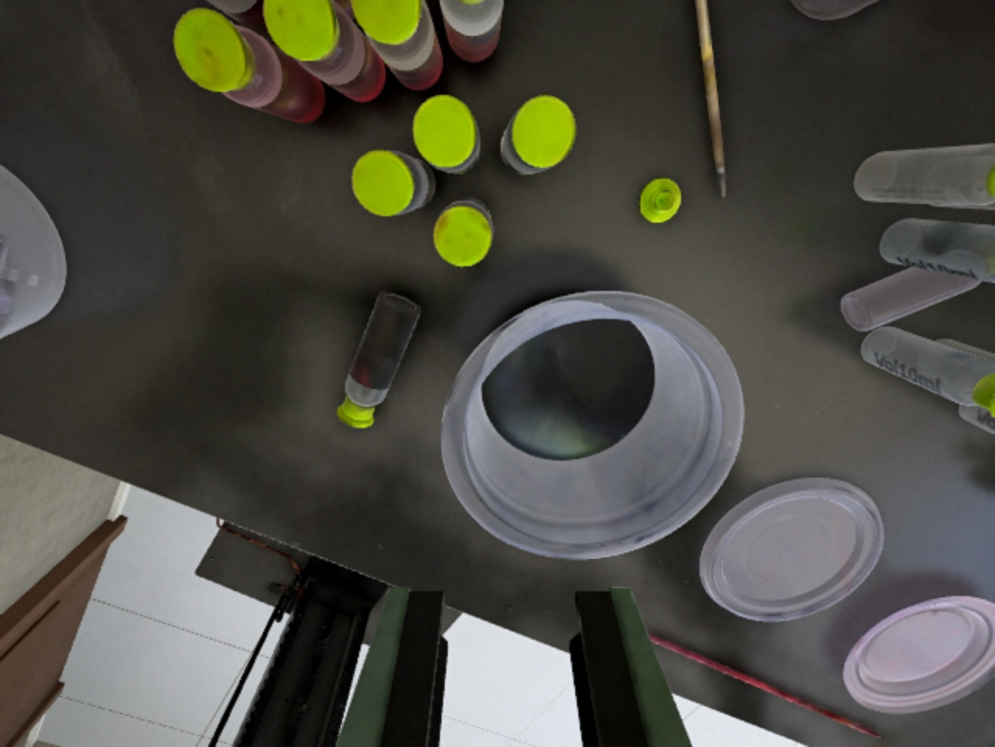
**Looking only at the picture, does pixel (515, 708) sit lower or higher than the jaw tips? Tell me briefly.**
In the picture, pixel (515, 708) appears lower than the jaw tips.

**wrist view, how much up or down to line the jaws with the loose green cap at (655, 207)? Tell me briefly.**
Moving 73 millimetres up aligns it.

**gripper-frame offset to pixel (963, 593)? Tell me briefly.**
Move 279 millimetres right, 148 millimetres down and 114 millimetres forward.

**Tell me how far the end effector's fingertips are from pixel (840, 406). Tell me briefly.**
It's 206 millimetres.

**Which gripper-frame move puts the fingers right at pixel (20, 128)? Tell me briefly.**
Move 175 millimetres left, 100 millimetres up and 122 millimetres forward.

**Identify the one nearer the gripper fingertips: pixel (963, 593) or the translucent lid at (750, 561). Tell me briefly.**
The answer is the translucent lid at (750, 561).

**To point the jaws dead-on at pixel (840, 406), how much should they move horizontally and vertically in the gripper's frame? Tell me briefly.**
You'd move 164 millimetres right and 19 millimetres down.

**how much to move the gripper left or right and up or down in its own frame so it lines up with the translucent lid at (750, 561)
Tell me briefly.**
Move 140 millimetres right and 116 millimetres down.

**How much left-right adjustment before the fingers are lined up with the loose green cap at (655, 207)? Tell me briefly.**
That's 58 millimetres right.

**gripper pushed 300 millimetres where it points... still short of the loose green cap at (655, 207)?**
No

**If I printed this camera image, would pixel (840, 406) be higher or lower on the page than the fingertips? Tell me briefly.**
In the camera image, pixel (840, 406) appears higher than the fingertips.

